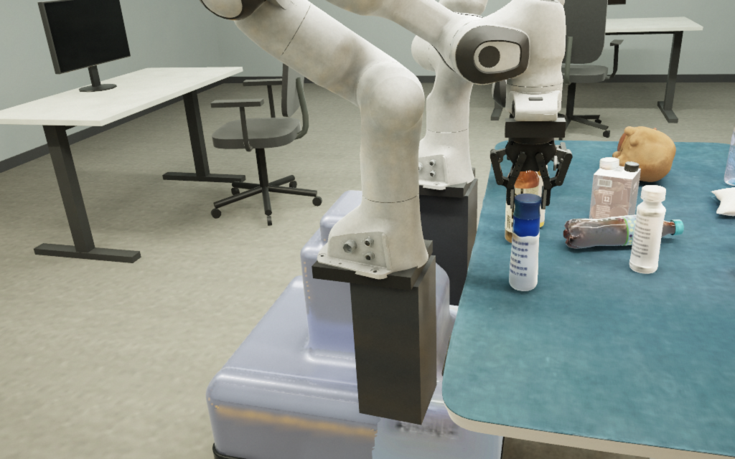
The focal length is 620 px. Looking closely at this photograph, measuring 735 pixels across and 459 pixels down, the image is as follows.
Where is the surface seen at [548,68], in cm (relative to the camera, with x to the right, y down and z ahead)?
(27.9, -24.9, 95.8)

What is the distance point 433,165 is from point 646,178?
21.41 inches

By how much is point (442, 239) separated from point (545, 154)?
2.201 feet

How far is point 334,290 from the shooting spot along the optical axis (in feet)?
4.898

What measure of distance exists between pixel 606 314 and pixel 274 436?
0.846 meters

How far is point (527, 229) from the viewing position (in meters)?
1.086

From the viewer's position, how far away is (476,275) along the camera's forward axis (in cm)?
120.9

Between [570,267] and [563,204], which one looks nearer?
[570,267]

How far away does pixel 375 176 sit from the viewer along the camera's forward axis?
1.135 metres

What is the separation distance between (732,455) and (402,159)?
2.163 ft

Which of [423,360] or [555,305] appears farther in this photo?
[423,360]

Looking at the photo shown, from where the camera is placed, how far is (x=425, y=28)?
103.0 cm

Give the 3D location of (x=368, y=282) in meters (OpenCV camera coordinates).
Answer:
(0.002, 0.102, 1.196)

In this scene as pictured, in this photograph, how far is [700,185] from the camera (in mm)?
1587

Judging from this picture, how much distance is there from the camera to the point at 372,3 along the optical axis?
2.999 feet

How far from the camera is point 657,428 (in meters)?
0.801

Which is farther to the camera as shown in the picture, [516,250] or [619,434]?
[516,250]
